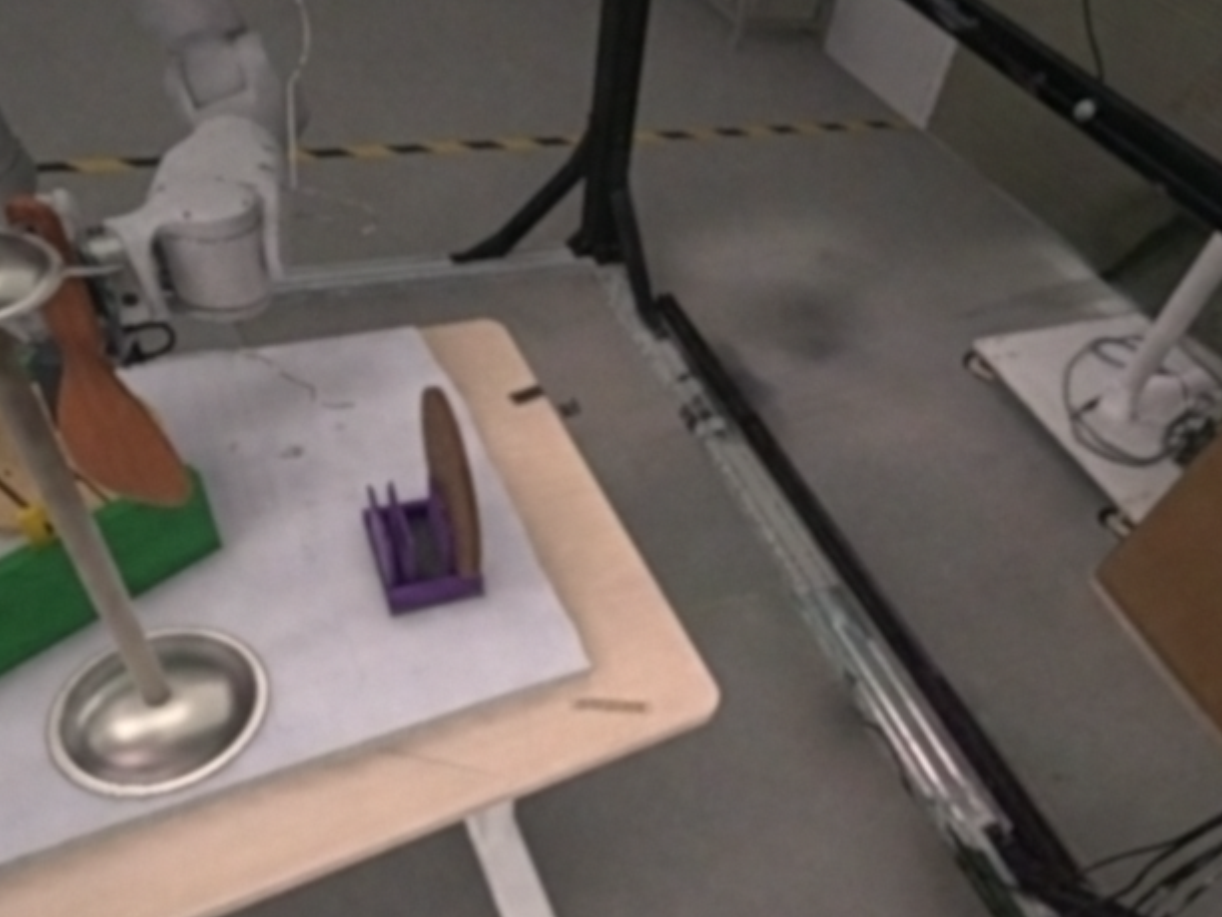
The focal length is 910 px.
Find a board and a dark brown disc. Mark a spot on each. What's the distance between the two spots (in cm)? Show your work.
Board: at (24, 600), depth ≈ 67.7 cm
Dark brown disc: at (438, 414), depth ≈ 75.1 cm
Offset in the image plane ≈ 32.0 cm
Depth offset = 75.1 - 67.7 = 7.4 cm
Total distance = sqrt(offset in the image plane^2 + depth offset^2) = sqrt(32.0^2 + 7.4^2) = 32.8 cm
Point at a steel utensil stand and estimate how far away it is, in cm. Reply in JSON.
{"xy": [118, 728], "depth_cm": 67.7}
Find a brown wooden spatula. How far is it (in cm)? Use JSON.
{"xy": [94, 420], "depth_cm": 56.1}
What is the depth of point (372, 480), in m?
0.903
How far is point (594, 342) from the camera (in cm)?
216.2
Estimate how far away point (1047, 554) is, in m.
1.989
